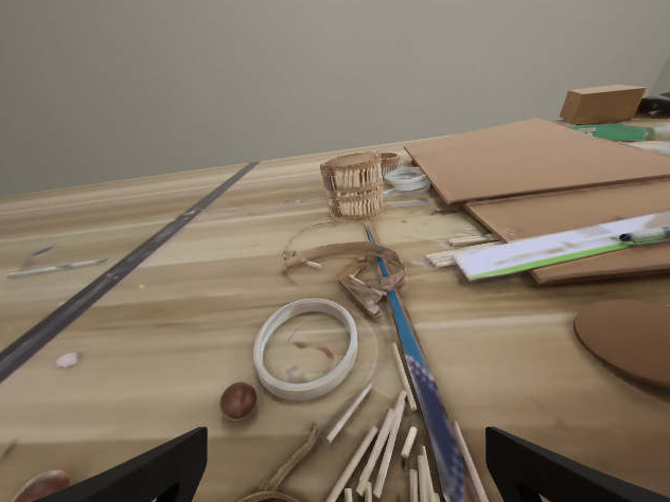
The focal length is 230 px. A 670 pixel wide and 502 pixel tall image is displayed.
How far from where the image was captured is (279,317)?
23.3 centimetres

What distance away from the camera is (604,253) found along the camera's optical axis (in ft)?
0.753

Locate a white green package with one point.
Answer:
(581, 249)

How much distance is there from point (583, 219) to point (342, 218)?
0.314 m

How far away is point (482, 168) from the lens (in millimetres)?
435

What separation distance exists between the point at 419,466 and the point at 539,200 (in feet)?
1.226

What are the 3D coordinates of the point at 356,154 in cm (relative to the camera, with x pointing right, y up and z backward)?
(4.0, 17.6, -41.8)

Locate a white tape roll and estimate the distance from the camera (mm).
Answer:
[274,386], 175 mm

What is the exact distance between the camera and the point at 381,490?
127 millimetres

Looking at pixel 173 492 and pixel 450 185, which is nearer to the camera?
pixel 173 492

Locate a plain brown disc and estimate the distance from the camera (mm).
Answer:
(604, 329), 180 mm

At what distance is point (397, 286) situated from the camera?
25.5cm

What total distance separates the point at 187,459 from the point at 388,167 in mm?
554

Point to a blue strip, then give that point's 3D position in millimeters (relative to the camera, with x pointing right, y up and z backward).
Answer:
(464, 491), at (69, -128, -123)

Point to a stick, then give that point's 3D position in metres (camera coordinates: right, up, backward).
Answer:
[366,441], at (0.019, -0.117, -0.143)

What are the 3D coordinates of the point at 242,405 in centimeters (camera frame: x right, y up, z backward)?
(-6.4, -10.6, -16.0)

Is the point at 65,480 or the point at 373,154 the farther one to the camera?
the point at 373,154

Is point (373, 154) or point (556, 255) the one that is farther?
point (373, 154)

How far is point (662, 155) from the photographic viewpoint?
36.1 cm

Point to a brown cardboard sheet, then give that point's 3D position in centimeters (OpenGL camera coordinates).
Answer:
(511, 213), at (24.4, 5.2, -31.8)

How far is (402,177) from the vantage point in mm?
534

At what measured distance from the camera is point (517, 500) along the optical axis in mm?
68

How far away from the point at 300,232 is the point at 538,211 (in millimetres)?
343
